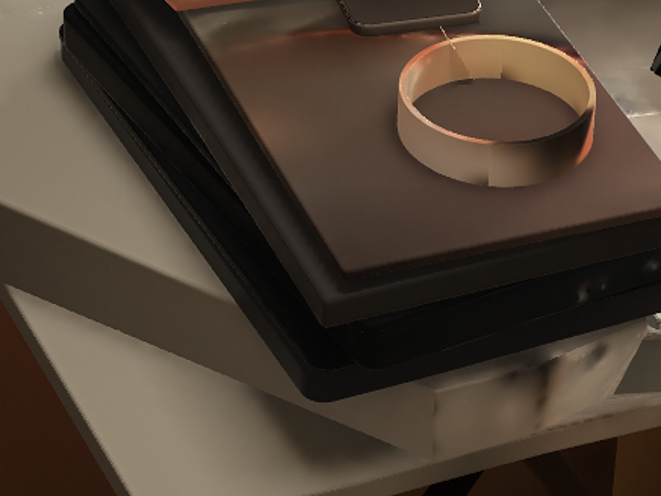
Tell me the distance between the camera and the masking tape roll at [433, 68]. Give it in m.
1.82
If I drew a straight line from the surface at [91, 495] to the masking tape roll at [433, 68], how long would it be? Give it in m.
0.72
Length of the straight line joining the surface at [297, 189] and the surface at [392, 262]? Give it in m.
0.07
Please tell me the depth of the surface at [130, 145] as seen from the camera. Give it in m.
1.91
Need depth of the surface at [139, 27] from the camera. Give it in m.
1.90
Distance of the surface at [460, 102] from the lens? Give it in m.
1.81
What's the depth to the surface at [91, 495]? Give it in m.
2.45
